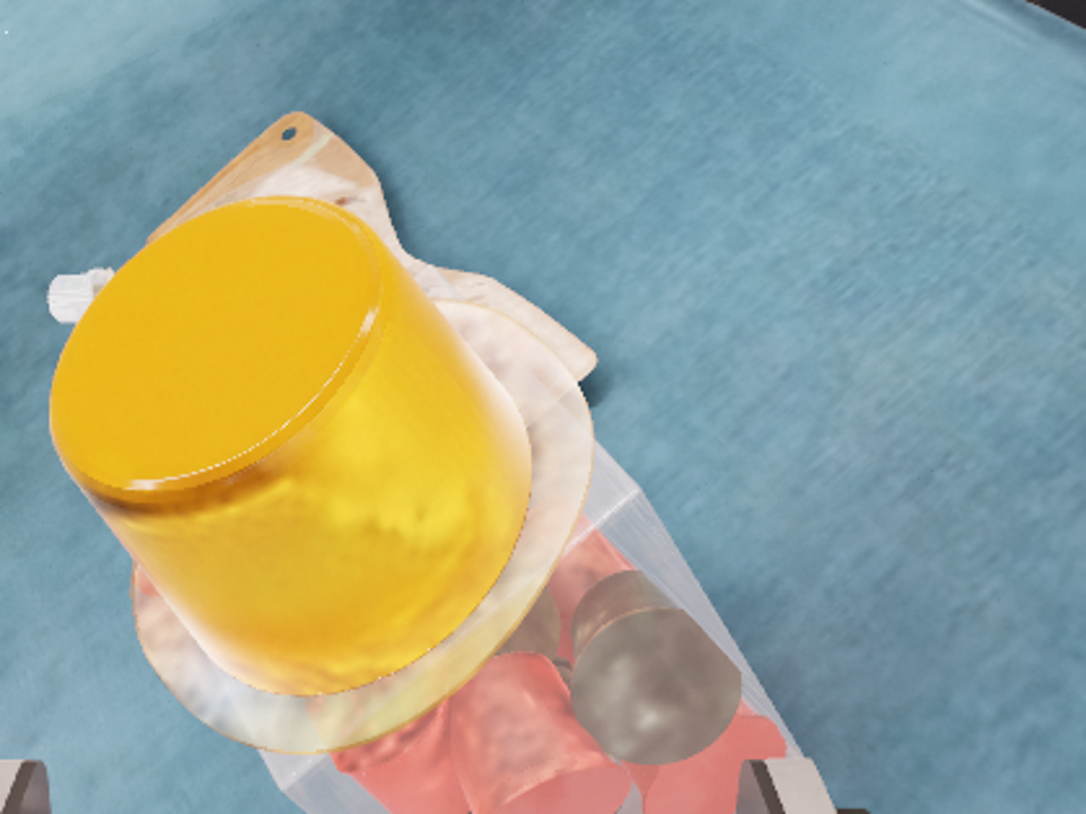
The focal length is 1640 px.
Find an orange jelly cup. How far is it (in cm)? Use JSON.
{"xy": [221, 454], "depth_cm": 24.6}
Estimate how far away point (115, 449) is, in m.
0.256
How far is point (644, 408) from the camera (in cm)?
43.1
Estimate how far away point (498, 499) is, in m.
0.274
